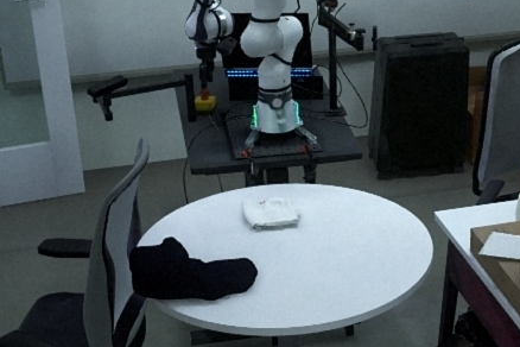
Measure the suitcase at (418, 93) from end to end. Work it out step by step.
True size ≈ 69.4 cm
Edges: (416, 170), (420, 33)
Size in pixels = √((420 − 416)² + (170 − 33)²) = 137 px
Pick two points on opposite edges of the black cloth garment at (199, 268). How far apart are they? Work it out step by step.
True size ≈ 36.6 cm
Edges: (129, 267), (257, 270)
Size in pixels = √((257 − 129)² + (270 − 267)²) = 128 px
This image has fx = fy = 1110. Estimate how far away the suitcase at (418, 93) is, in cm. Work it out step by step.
Distance from the camera = focal length × true size / size in pixels = 1110 × 69.4 / 137 = 562.3 cm
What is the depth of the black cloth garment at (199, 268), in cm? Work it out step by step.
Distance from the camera = focal length × true size / size in pixels = 1110 × 36.6 / 128 = 317.4 cm
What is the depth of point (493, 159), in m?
4.186
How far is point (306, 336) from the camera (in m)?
4.317
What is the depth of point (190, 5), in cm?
551.5
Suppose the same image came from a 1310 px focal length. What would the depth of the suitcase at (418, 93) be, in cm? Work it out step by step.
Distance from the camera = focal length × true size / size in pixels = 1310 × 69.4 / 137 = 663.6 cm
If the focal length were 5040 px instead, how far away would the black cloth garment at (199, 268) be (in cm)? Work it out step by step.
Distance from the camera = focal length × true size / size in pixels = 5040 × 36.6 / 128 = 1441.1 cm
